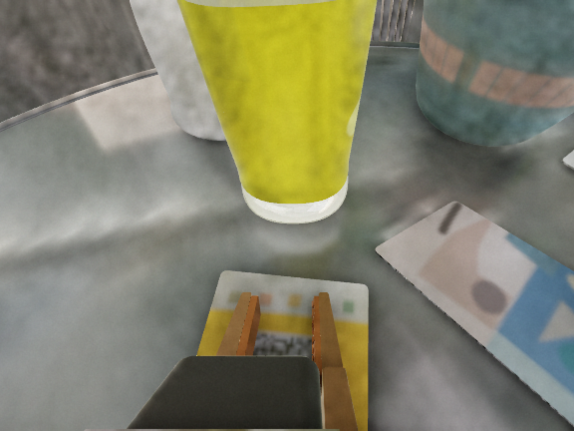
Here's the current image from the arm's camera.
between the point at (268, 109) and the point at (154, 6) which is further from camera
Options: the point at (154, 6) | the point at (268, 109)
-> the point at (154, 6)
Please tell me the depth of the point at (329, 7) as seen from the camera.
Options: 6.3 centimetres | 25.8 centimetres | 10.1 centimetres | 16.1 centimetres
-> 6.3 centimetres
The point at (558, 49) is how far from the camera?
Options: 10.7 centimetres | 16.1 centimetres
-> 10.7 centimetres
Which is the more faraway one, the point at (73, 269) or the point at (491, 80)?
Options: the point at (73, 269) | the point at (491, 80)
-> the point at (73, 269)
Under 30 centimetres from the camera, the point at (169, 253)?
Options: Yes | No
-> Yes
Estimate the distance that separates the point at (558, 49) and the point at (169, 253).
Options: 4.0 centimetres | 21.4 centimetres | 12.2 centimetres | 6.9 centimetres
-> 21.4 centimetres
